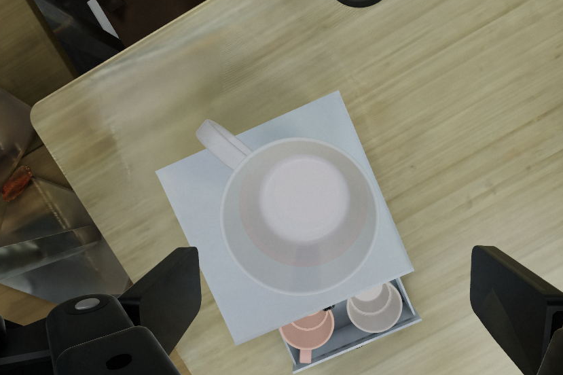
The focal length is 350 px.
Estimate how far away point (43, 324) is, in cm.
7.1
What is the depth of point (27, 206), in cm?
61.4
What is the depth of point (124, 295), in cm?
7.7
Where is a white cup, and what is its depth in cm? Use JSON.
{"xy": [316, 195], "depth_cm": 23.0}
